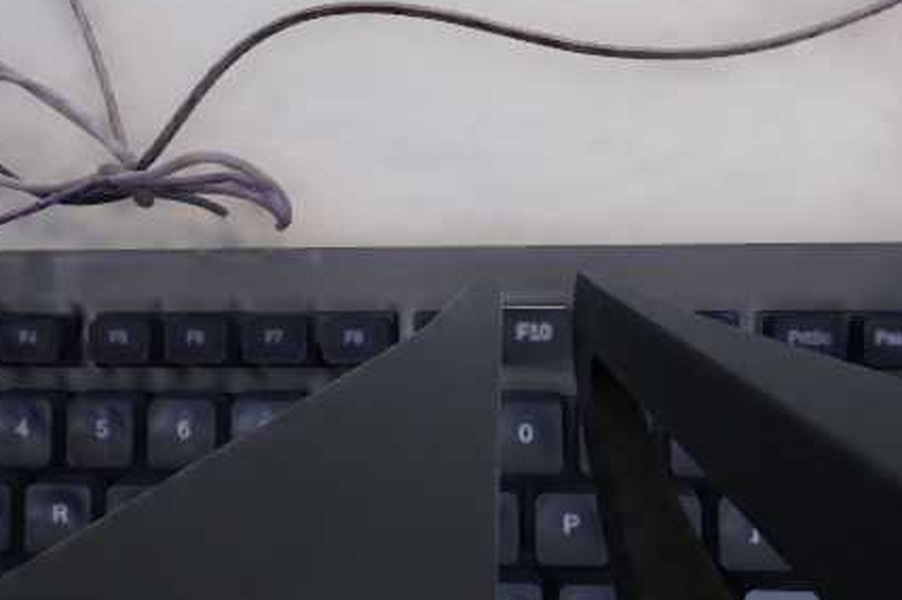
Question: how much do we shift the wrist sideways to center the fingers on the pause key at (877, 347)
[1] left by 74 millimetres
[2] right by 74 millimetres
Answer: 2

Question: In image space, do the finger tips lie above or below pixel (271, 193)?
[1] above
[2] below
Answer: 2

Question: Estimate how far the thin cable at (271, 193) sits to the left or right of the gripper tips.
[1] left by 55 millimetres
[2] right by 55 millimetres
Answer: 1

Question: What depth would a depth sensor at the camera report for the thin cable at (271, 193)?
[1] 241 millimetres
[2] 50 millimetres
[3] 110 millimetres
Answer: 3

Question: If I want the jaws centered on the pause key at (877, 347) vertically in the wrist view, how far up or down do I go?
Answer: Down by 18 millimetres.

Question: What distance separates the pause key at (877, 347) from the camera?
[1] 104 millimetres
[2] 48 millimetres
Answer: 1

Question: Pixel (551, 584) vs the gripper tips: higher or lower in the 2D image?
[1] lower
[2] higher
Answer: 1

